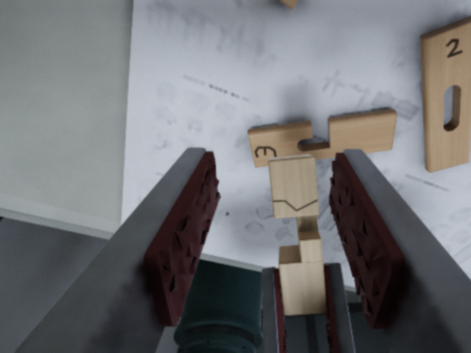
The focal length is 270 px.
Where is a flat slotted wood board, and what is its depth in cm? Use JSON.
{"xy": [454, 40], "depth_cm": 13.6}
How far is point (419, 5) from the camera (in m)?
0.134
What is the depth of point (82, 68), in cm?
15.2
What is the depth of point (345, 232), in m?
0.060
